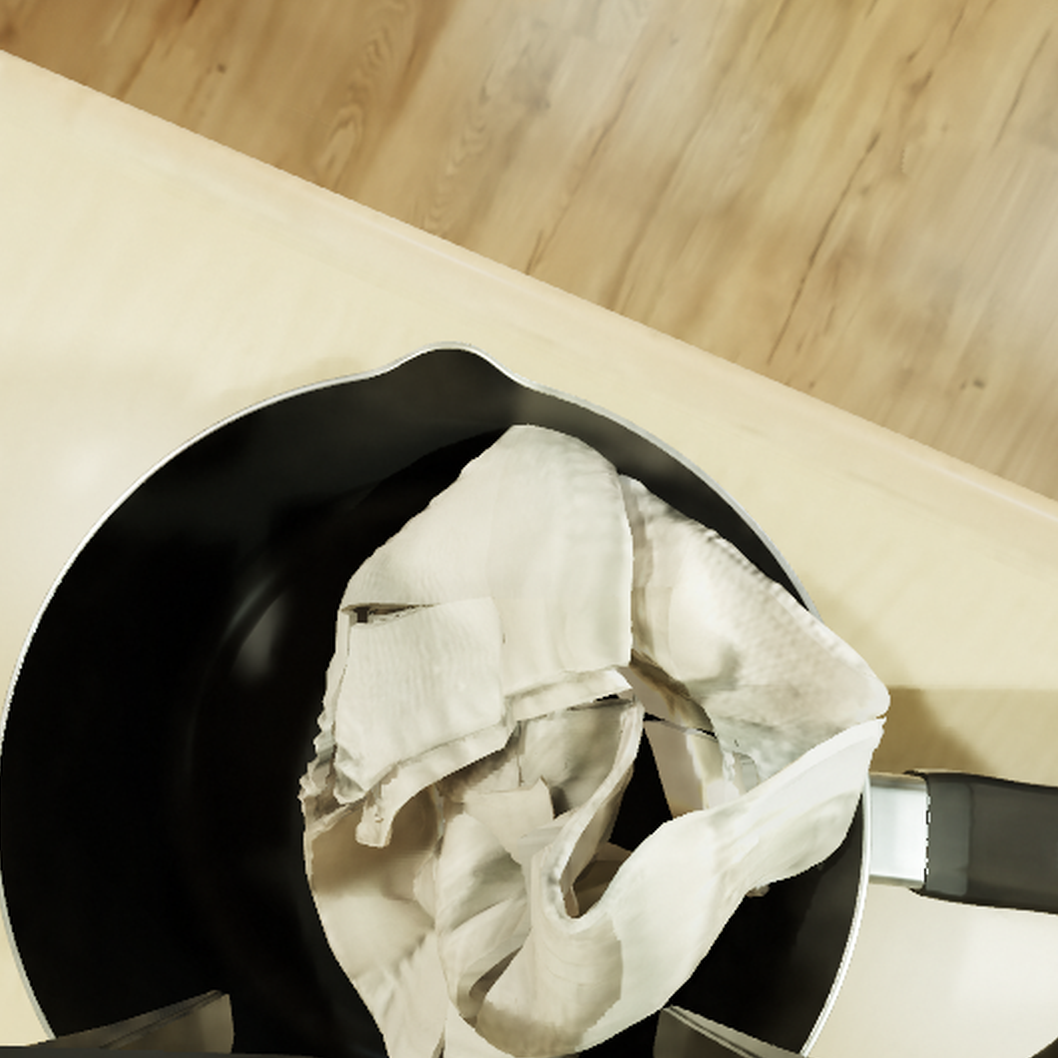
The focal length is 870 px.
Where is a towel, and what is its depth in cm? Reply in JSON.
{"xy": [571, 559], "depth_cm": 20.2}
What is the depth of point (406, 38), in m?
1.163
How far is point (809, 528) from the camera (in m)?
0.283
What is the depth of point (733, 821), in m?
0.171
